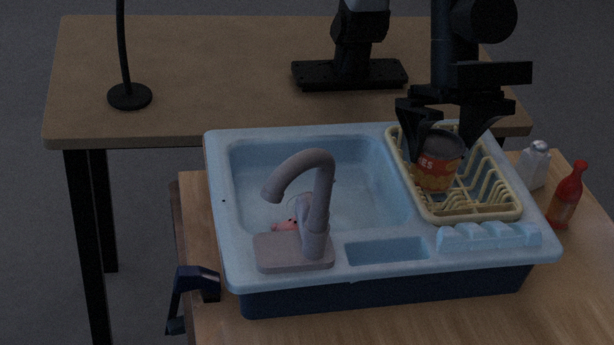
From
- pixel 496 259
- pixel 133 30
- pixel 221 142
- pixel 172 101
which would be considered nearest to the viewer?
pixel 496 259

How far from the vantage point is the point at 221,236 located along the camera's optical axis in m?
0.794

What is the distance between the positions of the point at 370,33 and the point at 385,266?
1.622ft

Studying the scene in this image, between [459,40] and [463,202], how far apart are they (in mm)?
198

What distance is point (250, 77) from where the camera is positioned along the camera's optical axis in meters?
1.246

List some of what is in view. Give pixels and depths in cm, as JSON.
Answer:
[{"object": "white shaker", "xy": [534, 168], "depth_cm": 101.2}, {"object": "grey faucet spout", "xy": [275, 193], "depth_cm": 65.0}, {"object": "yellow dish rack", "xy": [486, 211], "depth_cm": 87.9}, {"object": "blue clamp", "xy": [187, 282], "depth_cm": 80.3}]

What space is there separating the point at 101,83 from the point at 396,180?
559 millimetres

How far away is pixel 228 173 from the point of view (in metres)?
0.877

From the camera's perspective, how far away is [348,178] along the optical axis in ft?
3.207

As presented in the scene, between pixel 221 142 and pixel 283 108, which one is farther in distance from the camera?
pixel 283 108

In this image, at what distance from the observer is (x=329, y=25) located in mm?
1414

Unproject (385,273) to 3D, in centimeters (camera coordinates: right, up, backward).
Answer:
(8.5, -11.0, -78.3)

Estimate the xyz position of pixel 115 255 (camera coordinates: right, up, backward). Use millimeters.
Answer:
(-456, -198, -1710)

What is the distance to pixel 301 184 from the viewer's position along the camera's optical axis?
37.71 inches

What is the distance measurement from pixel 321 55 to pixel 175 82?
0.279m

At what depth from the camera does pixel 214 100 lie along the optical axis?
1183 mm

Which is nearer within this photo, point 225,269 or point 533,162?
point 225,269

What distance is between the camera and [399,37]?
1405 mm
